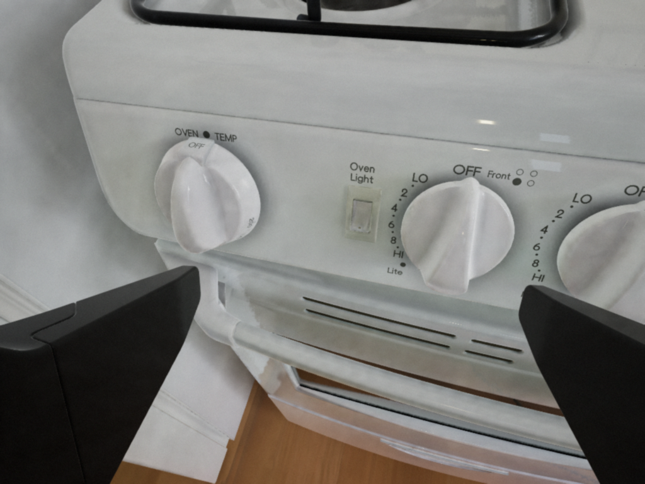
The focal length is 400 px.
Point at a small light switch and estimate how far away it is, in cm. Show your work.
Pixel: (361, 212)
Edges: (359, 231), (363, 200)
Apparent span = √((363 − 359)² + (231 − 200)²) = 31 px
Physical span ≈ 1.7 cm
Distance = focal length × physical span ÷ apparent span = 400 × 1.7 ÷ 31 = 21.9 cm
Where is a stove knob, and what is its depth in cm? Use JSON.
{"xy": [465, 225], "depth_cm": 16.6}
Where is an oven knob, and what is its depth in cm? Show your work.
Pixel: (202, 176)
Edges: (180, 142), (231, 241)
Apparent span = √((231 − 180)² + (241 − 142)²) = 111 px
Physical span ≈ 5.7 cm
Distance = focal length × physical span ÷ apparent span = 400 × 5.7 ÷ 111 = 20.5 cm
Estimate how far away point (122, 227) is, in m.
0.421
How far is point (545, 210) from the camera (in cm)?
18.4
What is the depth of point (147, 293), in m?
0.084
